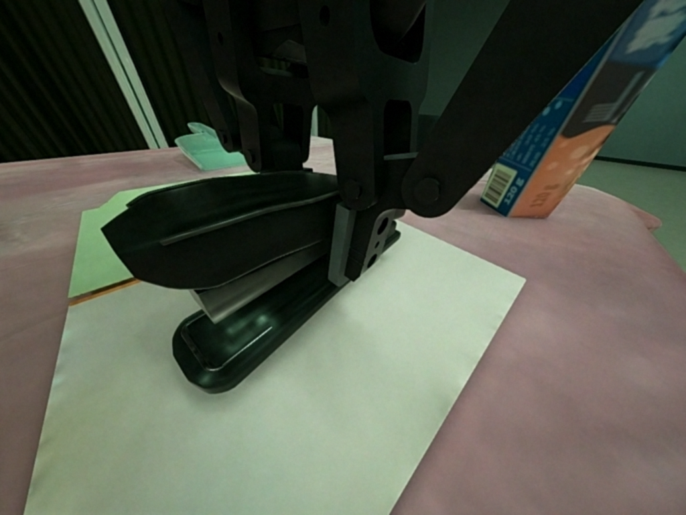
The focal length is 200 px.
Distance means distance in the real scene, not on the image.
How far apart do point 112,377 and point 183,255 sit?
8.2cm

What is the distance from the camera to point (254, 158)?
0.248ft

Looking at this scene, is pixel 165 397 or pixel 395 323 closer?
pixel 165 397

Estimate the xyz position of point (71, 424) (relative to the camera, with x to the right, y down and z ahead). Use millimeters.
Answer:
(-88, 54, 66)

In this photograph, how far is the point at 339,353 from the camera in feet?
0.288

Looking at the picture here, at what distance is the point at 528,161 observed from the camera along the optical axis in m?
0.194

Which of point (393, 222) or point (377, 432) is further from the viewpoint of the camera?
point (393, 222)

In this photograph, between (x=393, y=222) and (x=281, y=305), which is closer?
(x=281, y=305)

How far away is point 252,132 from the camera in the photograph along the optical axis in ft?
0.229

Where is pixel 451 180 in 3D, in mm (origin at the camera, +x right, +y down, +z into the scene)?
(21, -15, 38)

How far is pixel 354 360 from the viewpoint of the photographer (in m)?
0.086

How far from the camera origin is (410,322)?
0.101m

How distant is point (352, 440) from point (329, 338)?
1.44 inches

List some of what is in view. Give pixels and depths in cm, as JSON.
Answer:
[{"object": "black stapler", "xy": [272, 269], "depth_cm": 6.6}]

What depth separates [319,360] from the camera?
0.085 m

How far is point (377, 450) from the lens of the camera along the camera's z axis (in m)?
0.064

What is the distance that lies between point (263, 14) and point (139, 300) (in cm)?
13.2

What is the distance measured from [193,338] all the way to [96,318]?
7.5 centimetres
